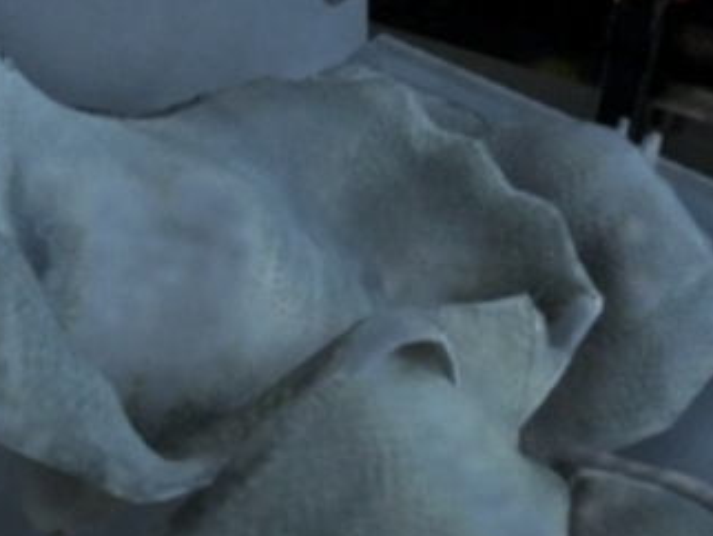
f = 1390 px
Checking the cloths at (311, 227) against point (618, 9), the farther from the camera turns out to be point (618, 9).
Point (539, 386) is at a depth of 177 millimeters.
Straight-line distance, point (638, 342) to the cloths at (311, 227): 52 millimeters.
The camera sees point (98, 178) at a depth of 184 millimeters.
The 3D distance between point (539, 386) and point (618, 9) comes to 455 millimeters.
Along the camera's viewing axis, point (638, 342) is 205 millimeters out.
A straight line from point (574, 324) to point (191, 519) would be 67 millimeters long.
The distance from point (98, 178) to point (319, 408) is 53 millimeters.
